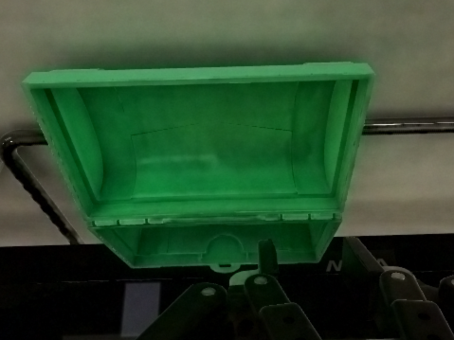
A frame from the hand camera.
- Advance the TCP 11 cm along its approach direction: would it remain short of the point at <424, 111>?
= no
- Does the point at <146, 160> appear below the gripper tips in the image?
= no
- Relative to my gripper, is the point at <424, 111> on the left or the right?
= right
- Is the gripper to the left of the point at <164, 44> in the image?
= no
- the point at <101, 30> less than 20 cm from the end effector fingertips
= yes
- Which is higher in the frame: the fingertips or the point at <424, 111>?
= the point at <424, 111>
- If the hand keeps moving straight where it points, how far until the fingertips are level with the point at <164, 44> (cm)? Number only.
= 1.6
